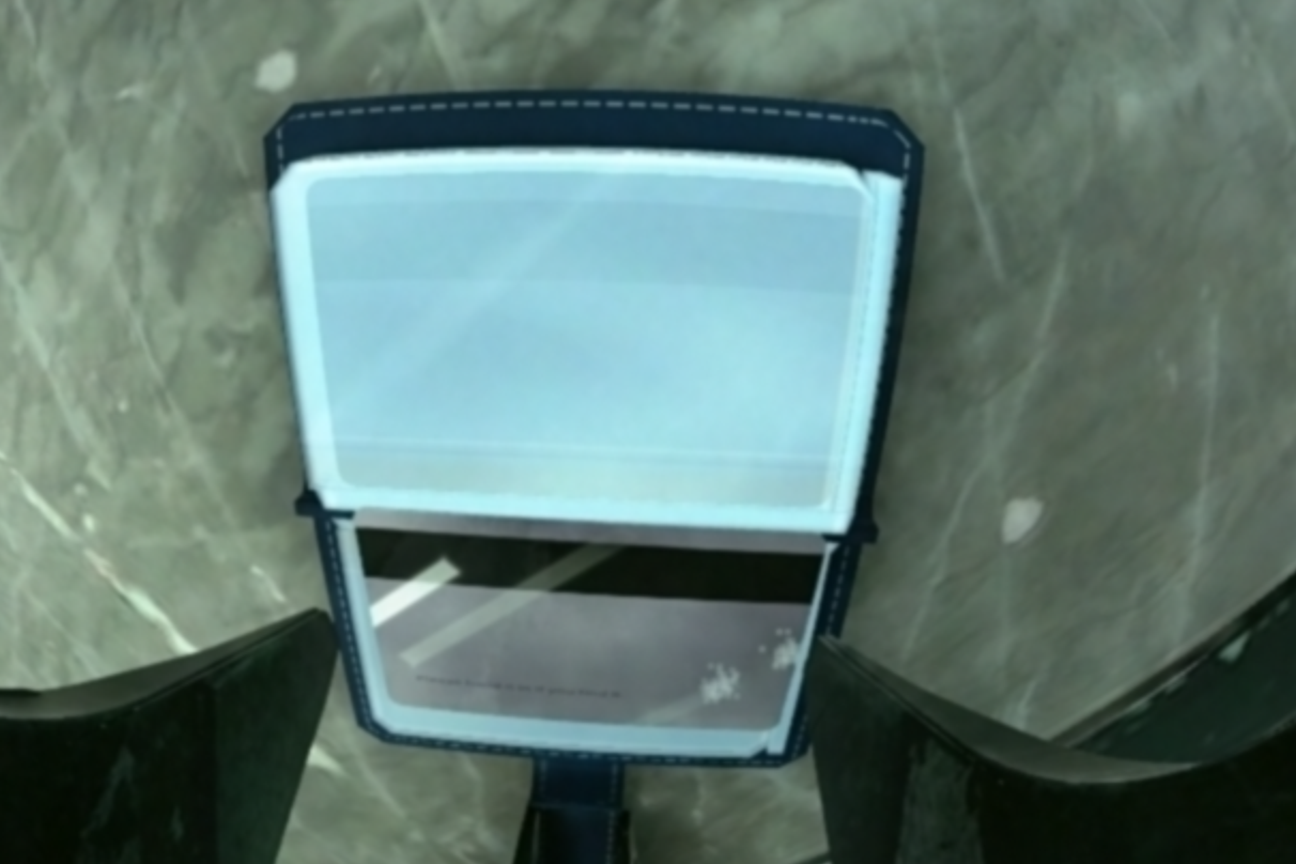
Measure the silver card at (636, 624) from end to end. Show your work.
Actual span ≈ 8.5 cm
Endpoints: (370, 610), (804, 633)
Span in the image = √((804 - 370)² + (633 - 610)²) = 435 px
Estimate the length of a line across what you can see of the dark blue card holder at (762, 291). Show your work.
Actual span ≈ 10.7 cm
Endpoints: (295, 510), (872, 510)
Span in the image = 872 - 295 = 577 px
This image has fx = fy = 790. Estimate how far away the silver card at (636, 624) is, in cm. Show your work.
Distance from the camera = focal length × actual span / span in the image = 790 × 8.5 / 435 = 15.4 cm
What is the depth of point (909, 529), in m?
0.143
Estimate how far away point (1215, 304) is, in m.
0.113
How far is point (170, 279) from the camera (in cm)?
13.4
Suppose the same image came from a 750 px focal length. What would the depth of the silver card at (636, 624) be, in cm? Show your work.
Distance from the camera = focal length × actual span / span in the image = 750 × 8.5 / 435 = 14.7 cm
